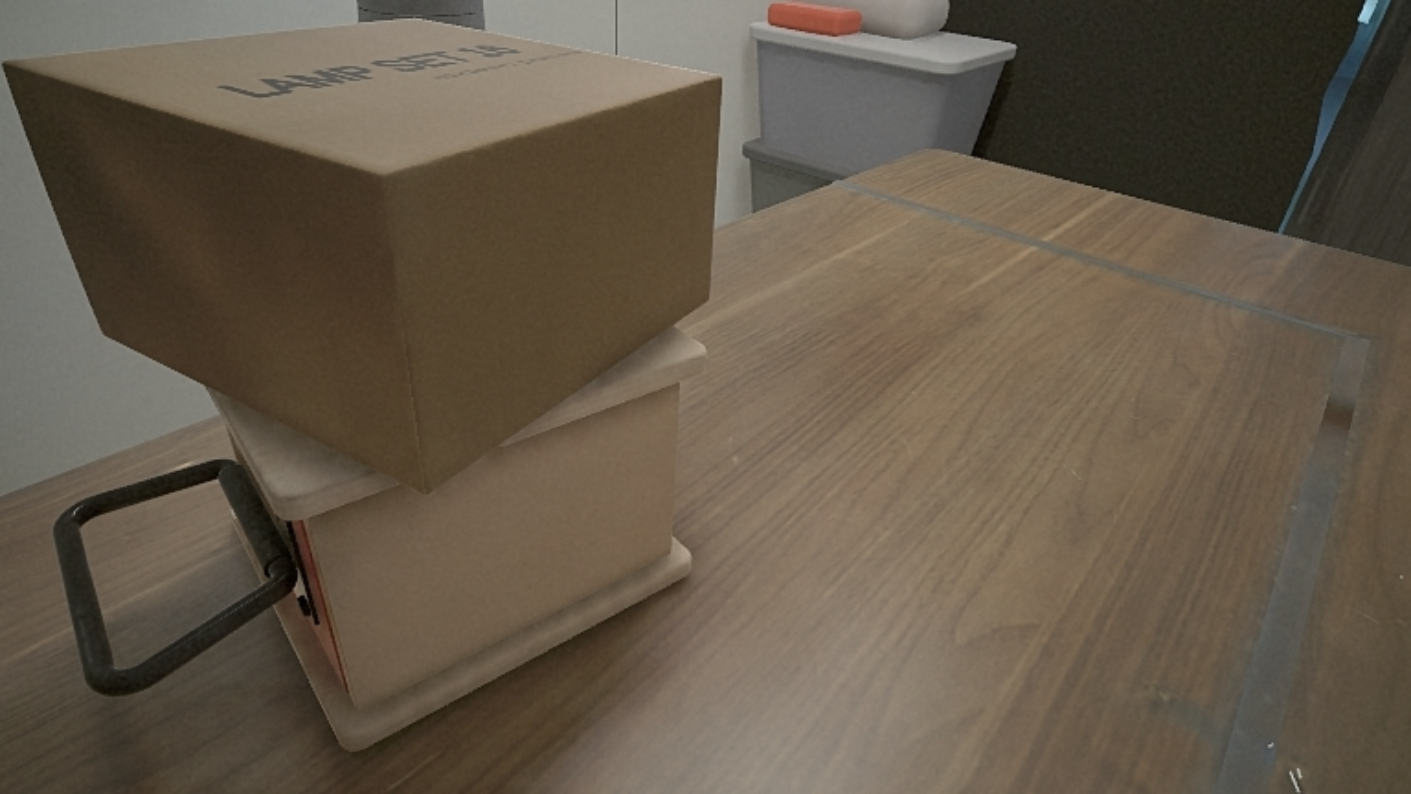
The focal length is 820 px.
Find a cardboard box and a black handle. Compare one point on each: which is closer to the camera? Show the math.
Cardboard box: pixel (239, 236), depth ≈ 20.9 cm
Black handle: pixel (294, 555), depth ≈ 26.6 cm
Depths: 20.9 < 26.6
Answer: cardboard box
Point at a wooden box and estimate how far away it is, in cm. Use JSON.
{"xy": [586, 486], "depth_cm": 29.9}
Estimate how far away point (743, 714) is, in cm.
29.8
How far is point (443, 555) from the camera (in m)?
0.270
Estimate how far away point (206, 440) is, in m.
0.416
